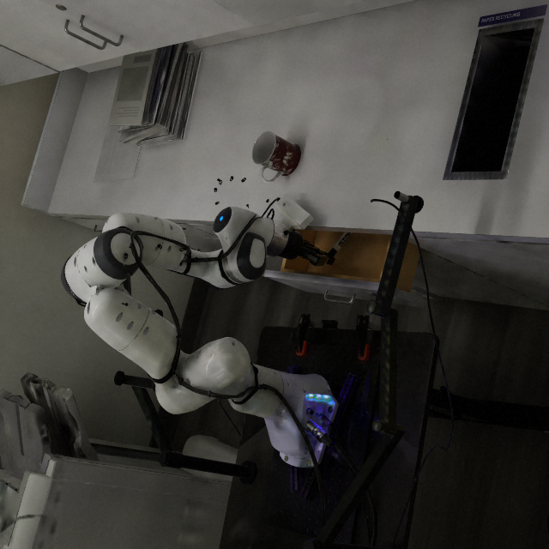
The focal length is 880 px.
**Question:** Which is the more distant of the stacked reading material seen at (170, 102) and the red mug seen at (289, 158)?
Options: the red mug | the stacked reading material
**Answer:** the stacked reading material

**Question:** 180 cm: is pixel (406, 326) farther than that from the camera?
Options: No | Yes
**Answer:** Yes

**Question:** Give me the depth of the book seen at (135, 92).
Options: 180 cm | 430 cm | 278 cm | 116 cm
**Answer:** 278 cm

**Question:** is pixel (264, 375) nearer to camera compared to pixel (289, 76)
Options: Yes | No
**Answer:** Yes

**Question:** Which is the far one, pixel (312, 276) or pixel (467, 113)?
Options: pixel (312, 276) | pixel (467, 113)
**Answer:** pixel (312, 276)

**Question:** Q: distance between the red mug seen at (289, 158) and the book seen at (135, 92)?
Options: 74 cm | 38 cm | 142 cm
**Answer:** 74 cm

